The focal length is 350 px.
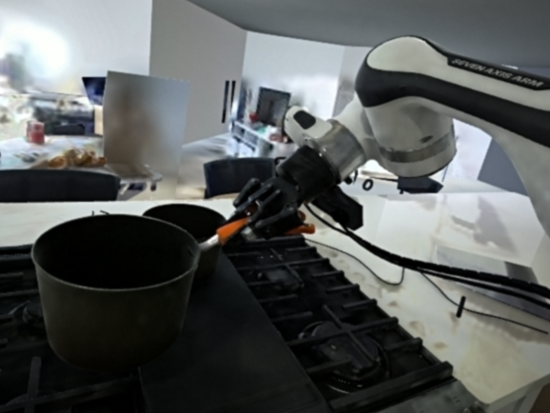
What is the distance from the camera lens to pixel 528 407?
836 mm

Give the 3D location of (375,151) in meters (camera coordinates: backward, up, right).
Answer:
(-0.500, 0.078, 0.142)

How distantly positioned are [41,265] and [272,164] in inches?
45.27

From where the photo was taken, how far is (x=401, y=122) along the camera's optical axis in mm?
410

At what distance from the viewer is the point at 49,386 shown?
496 millimetres

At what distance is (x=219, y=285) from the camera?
71.1cm

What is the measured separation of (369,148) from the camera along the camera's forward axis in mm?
500

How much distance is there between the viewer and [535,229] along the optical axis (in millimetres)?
1551

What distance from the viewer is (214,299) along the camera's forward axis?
26.30 inches

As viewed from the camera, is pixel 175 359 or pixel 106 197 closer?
pixel 175 359

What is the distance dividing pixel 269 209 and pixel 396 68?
0.772 ft

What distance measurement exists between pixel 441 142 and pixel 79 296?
17.23 inches

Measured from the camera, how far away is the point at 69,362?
39.2 cm

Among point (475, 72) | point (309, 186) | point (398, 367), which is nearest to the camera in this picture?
point (475, 72)

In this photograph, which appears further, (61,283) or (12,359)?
(12,359)

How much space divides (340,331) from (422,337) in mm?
196

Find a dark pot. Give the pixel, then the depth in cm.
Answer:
(147, 269), 53.6 cm

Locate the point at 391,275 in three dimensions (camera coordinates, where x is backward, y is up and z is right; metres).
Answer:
(-0.940, -0.181, 0.306)

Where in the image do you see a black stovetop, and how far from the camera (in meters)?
(363, 400), 0.516 meters
